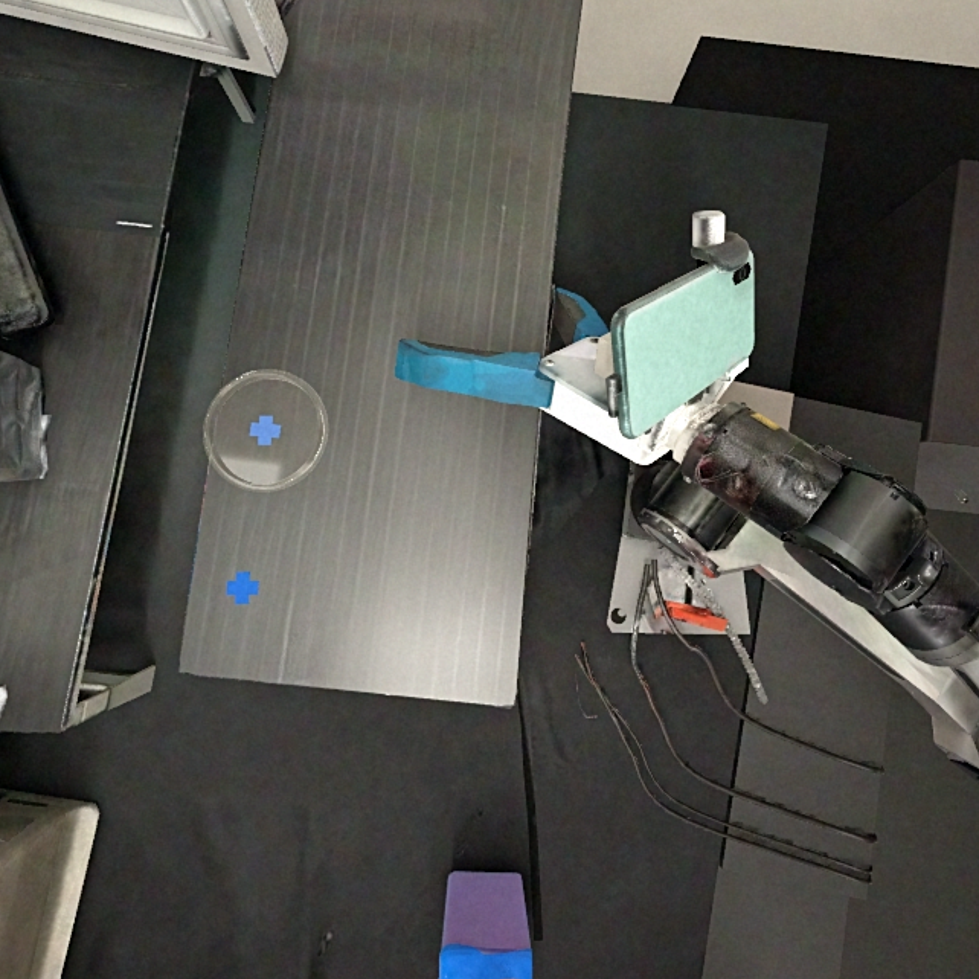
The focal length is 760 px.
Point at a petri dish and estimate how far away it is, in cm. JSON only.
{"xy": [249, 444], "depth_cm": 58.8}
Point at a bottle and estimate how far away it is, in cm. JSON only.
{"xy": [473, 914], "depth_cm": 60.5}
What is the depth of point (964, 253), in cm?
83.5
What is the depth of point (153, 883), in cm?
67.8
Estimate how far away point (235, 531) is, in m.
0.578
